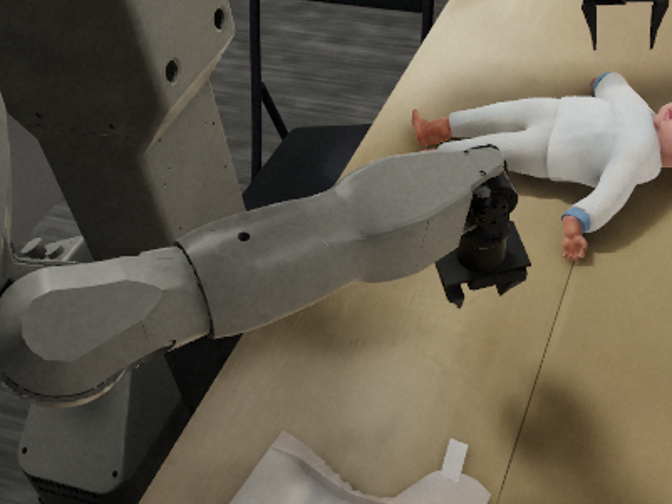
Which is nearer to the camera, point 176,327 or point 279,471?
point 176,327

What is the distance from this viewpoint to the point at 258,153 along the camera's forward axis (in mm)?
2160

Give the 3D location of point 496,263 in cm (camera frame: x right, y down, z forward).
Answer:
(18.3, 1.3, 100.9)

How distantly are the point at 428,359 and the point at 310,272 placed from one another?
415 mm

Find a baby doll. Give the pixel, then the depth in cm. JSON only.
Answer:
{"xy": [604, 151], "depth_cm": 132.0}

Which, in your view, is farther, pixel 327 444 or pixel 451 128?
pixel 451 128

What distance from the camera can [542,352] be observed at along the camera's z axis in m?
1.165

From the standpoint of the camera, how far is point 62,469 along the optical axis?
5.175 feet

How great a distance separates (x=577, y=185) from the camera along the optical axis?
1.395 meters

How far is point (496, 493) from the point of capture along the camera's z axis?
102.6 cm

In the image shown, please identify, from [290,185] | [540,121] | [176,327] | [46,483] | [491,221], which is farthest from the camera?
[290,185]

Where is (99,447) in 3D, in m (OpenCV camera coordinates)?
(-0.396, 0.332, 1.565)

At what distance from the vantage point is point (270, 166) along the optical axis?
2033mm

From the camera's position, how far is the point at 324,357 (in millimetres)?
1213

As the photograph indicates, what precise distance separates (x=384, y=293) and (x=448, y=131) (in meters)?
0.355

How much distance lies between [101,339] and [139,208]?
492 mm

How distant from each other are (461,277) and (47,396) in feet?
1.526

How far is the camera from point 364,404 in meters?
1.147
